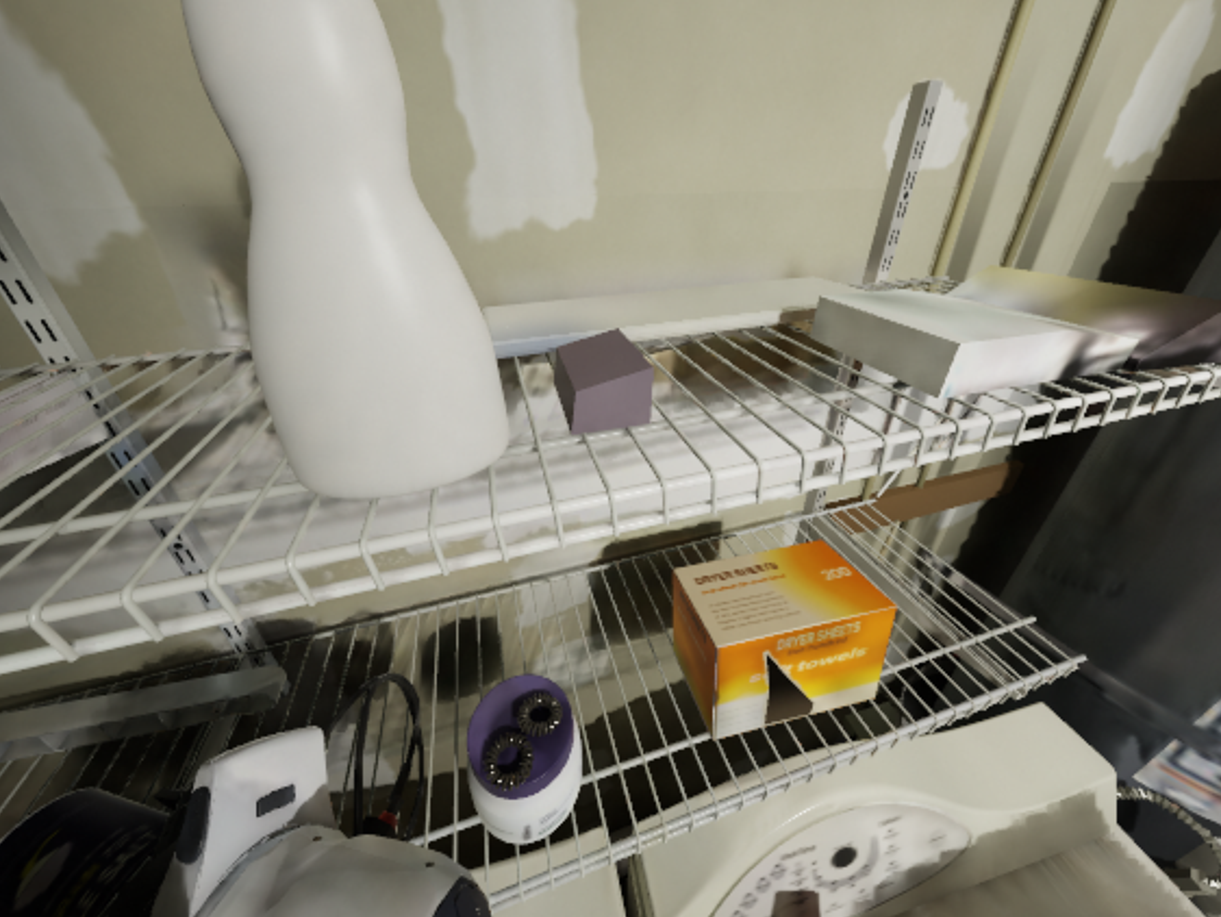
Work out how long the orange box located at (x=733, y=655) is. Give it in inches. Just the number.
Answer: 8.9
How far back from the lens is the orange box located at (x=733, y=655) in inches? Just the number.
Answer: 15.0
